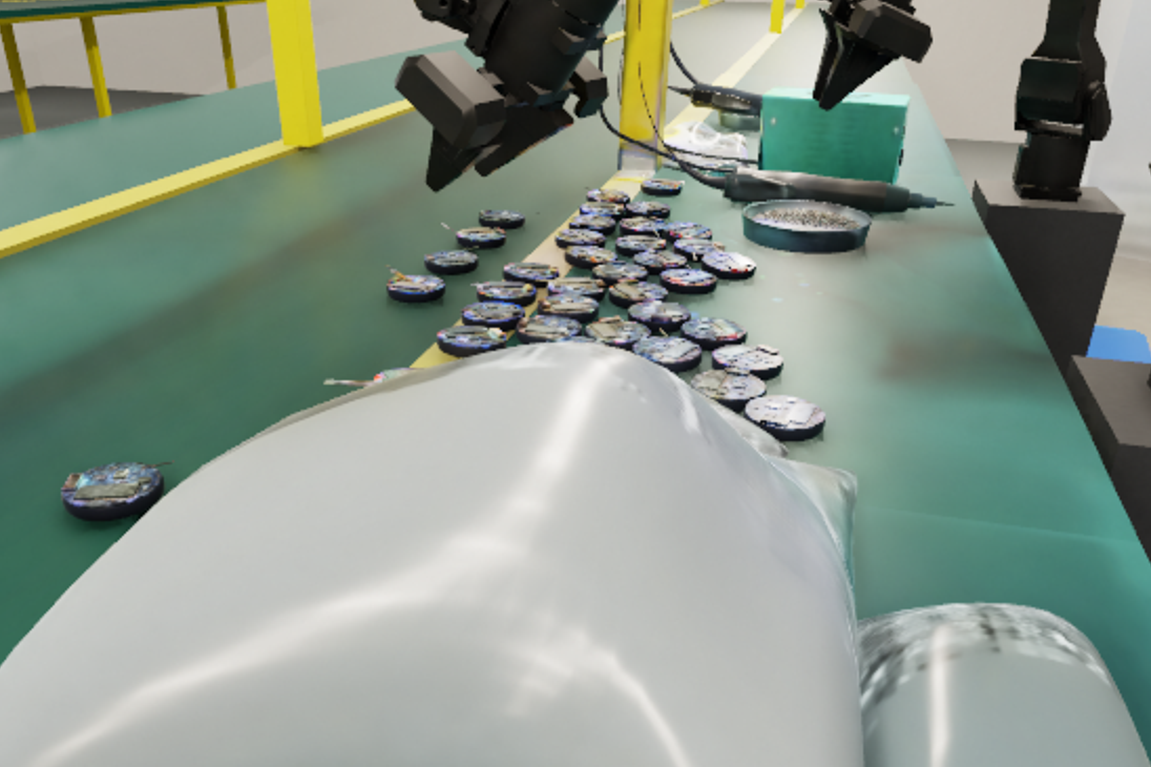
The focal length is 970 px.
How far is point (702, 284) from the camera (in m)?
0.758
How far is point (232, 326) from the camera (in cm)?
70.0
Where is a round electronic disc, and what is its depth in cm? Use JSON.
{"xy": [114, 486], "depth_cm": 47.0}
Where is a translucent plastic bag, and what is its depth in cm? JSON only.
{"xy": [570, 520], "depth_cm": 29.8}
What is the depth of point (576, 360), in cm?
37.5
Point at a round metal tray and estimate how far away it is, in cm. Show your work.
Pixel: (818, 238)
Endpoints: (741, 220), (867, 233)
Size in the image = √((867 − 741)² + (233 − 220)²) = 127 px
Real size ≈ 11.5 cm
Distance = focal length × real size ÷ size in the image = 970 × 11.5 ÷ 127 = 87.8 cm
